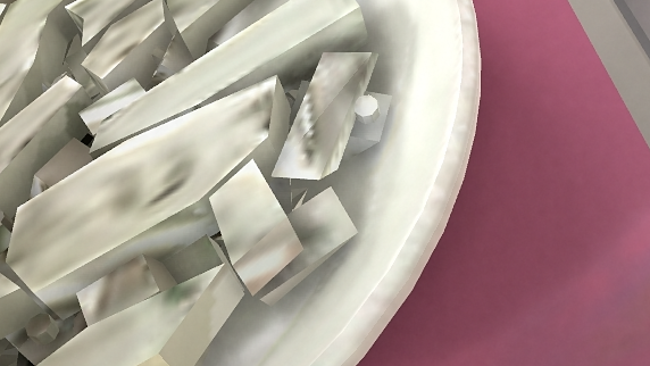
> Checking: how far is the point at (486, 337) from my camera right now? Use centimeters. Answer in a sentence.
The camera sees the point at (486, 337) at a depth of 15.1 cm.
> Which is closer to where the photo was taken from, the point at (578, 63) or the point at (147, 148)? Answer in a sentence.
The nearer to the camera, of the point at (578, 63) and the point at (147, 148), is the point at (147, 148).
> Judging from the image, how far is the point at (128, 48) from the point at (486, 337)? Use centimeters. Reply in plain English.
Straight-line distance, the point at (128, 48) to the point at (486, 337): 11.2 cm.
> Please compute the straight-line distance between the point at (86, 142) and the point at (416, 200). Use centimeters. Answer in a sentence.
The distance separating the point at (86, 142) and the point at (416, 200) is roughly 10.0 cm.
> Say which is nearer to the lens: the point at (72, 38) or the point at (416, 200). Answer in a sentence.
Of the point at (72, 38) and the point at (416, 200), the one in front from the camera's view is the point at (416, 200).
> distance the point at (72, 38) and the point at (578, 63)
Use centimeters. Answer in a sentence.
The straight-line distance between the point at (72, 38) and the point at (578, 63) is 14.4 cm.
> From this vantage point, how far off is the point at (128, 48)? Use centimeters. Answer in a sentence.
Judging by eye, the point at (128, 48) is 18.4 cm from the camera.
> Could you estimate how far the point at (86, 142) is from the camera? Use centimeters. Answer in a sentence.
The point at (86, 142) lies at roughly 18.8 cm from the camera.
